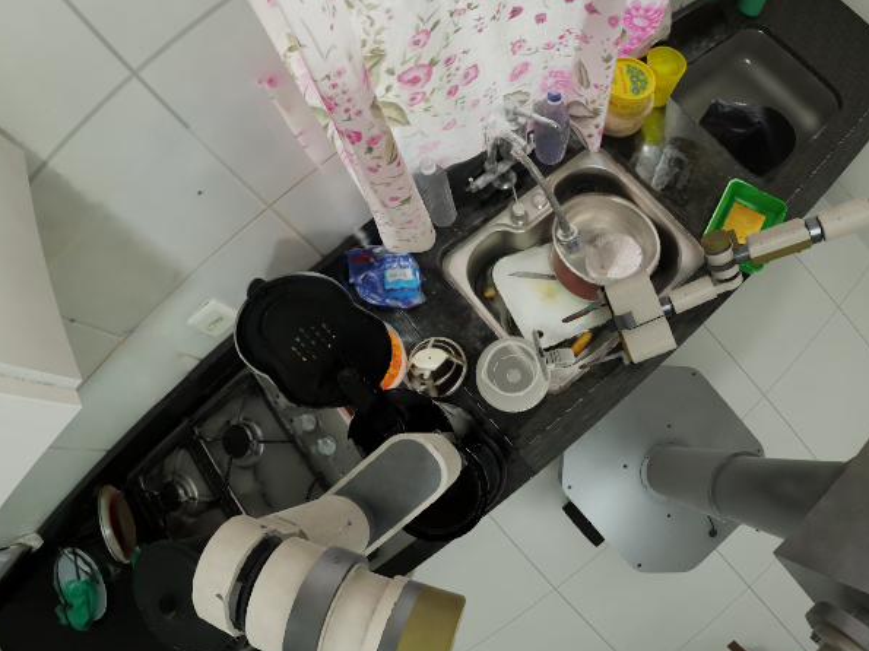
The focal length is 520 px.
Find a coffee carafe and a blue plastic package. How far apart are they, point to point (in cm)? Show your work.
Coffee carafe: pixel (510, 387), depth ≈ 104.3 cm
Blue plastic package: pixel (396, 278), depth ≈ 109.5 cm
Difference in the image plane ≈ 33.3 cm
Depth difference = 109.5 - 104.3 = 5.2 cm
Distance = sqrt(difference in the image plane^2 + depth difference^2) = sqrt(33.3^2 + 5.2^2) = 33.7 cm
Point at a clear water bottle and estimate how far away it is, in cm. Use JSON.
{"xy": [437, 203], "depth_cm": 102.7}
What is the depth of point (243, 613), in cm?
14.6
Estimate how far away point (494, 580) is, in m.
1.738
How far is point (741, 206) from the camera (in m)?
1.098
